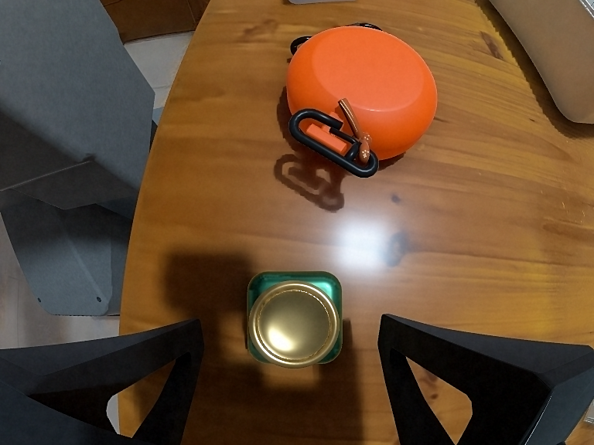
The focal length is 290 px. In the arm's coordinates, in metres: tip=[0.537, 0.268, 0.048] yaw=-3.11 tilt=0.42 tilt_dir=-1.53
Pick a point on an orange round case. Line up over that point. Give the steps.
Orange round case: pixel (363, 81)
Going straight down, the gripper lands at: (289, 331)
Gap right in the image ~ 0.032 m
Gap up in the image ~ 0.107 m
Image right, in the arm's axes = (cos(yaw), sin(yaw)) = (cos(-3.11), sin(-3.11)) = (-1.000, -0.032)
Image up, in the arm's axes = (-sin(yaw), cos(yaw)) = (0.032, -1.000)
Move = gap right * image right + gap up * image up = 0.032 * (-1.000, -0.032) + 0.107 * (0.032, -1.000) = (-0.029, -0.108) m
New position = tip + move = (0.537, 0.268) + (-0.029, -0.108) = (0.508, 0.160) m
Distance to move = sqrt((-0.029)**2 + (-0.108)**2) = 0.112 m
Lined up already (within 0.02 m)? 0.112 >= 0.02, so no
